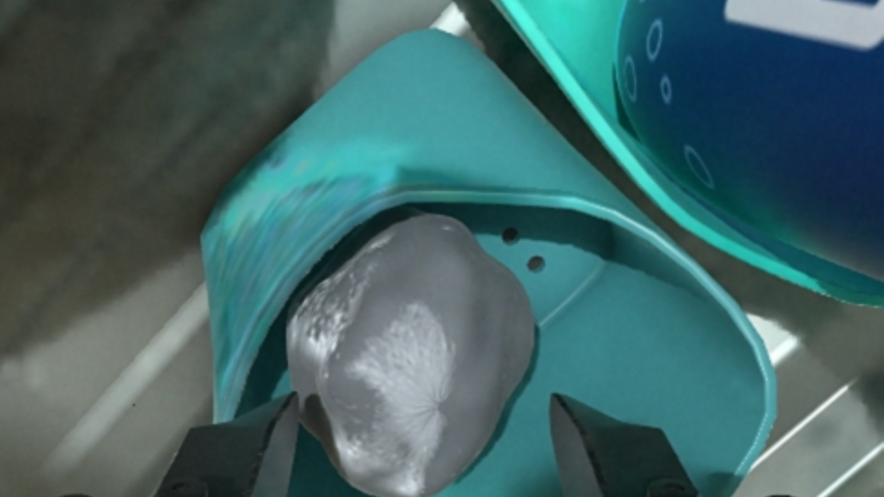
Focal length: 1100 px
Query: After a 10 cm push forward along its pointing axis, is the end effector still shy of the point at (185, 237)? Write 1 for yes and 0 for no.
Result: 0
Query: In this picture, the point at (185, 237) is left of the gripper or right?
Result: Left.
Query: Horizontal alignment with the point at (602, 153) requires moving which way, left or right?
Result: Right.
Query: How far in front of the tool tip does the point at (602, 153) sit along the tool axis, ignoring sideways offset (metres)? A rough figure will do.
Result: Approximately 0.06 m.
